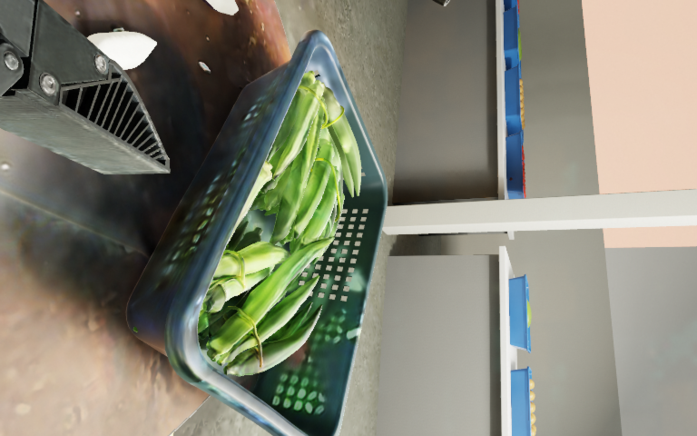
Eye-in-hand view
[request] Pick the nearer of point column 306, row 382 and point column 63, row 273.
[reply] point column 63, row 273
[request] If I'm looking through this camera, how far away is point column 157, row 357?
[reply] 35.9 centimeters
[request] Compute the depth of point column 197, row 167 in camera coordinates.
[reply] 41.0 centimeters
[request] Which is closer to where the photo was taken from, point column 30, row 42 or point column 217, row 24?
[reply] point column 30, row 42
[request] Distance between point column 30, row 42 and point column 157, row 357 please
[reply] 30.4 centimeters
